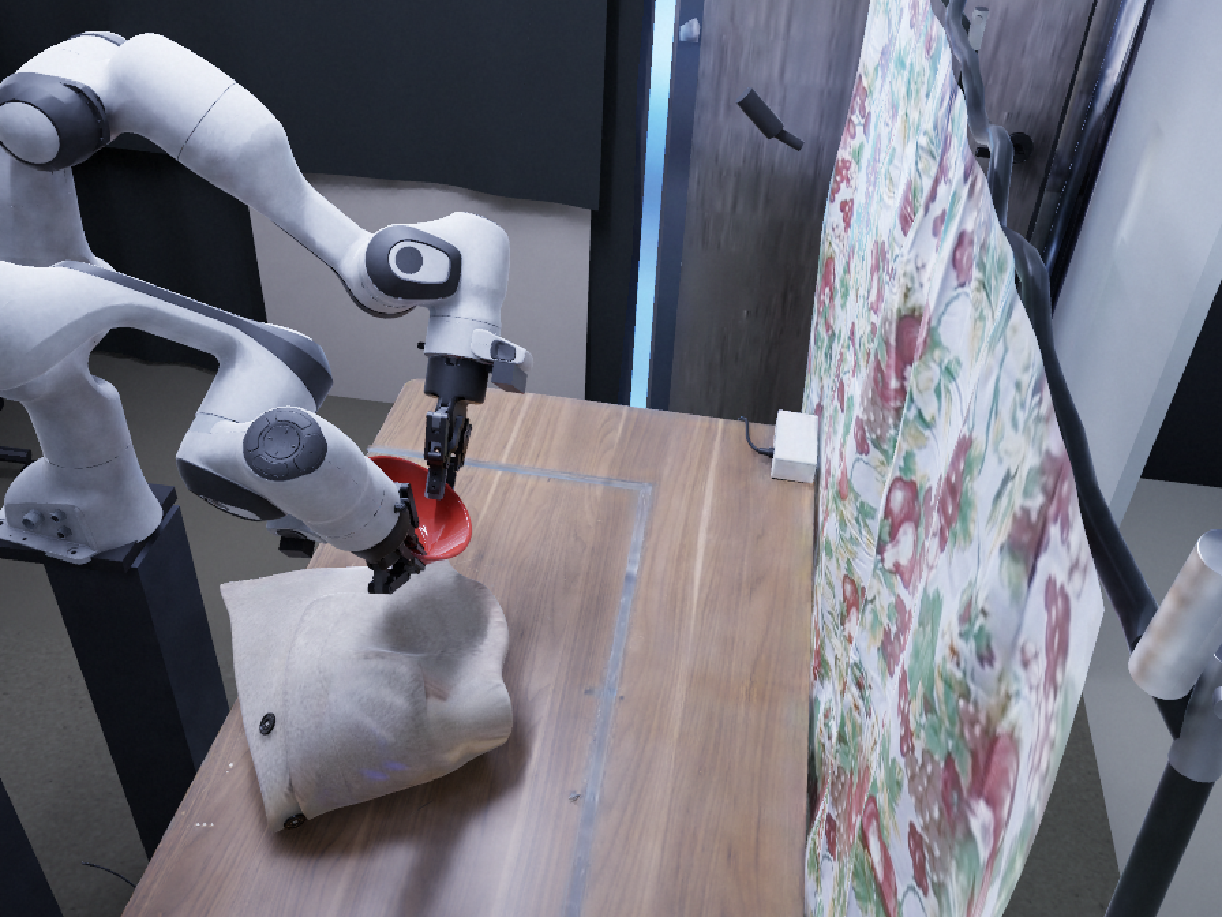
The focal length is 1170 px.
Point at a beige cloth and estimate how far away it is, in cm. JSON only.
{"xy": [394, 697], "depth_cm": 134.2}
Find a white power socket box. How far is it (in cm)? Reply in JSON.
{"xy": [787, 442], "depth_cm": 196.1}
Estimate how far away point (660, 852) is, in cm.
138.1
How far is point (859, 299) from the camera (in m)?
1.575
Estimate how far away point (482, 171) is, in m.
2.971
